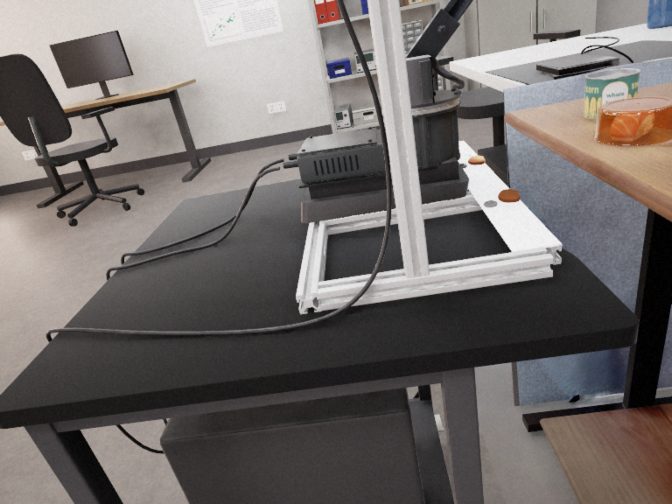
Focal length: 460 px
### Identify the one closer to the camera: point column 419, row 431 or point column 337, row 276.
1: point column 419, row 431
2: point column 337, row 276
2: point column 337, row 276

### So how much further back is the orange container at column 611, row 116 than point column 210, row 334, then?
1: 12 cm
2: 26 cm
1: 12 cm

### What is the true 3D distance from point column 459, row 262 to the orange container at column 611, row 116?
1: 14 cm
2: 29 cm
2: 29 cm

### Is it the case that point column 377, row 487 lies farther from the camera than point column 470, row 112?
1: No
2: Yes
1: No

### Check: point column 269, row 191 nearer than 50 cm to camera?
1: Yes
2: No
2: No

